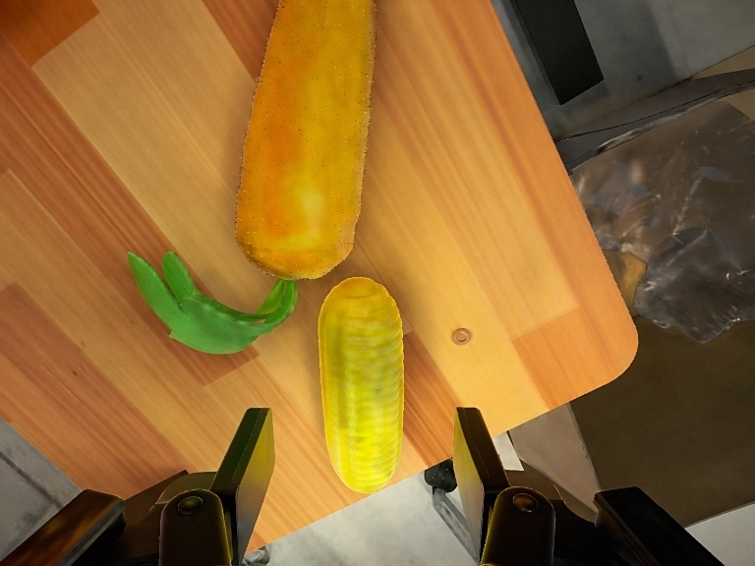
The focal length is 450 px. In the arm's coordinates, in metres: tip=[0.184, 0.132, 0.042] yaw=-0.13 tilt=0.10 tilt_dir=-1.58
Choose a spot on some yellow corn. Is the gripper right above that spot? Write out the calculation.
Yellow corn: pixel (371, 445)
Going straight down, the gripper lands at: (364, 403)
Offset right in the picture ≈ 0.001 m
Offset up in the picture ≈ -0.019 m
Picture right, in the arm's axes = (cos(yaw), sin(yaw)) = (cos(-0.13), sin(-0.13)) = (0.992, -0.130)
Picture up, in the arm's axes = (-sin(yaw), cos(yaw)) = (0.130, 0.992)
Move = offset right · picture right + offset up · picture up = 0.001 · (0.992, -0.130) + (-0.019) · (0.130, 0.992) = (-0.001, -0.019) m
Goal = tip + move = (0.184, 0.132) + (-0.001, -0.019) = (0.183, 0.113) m
Distance to move = √((-0.001)² + (-0.019)²) = 0.019 m
Lined up (within 0.02 m)? 0.019 < 0.02, so yes
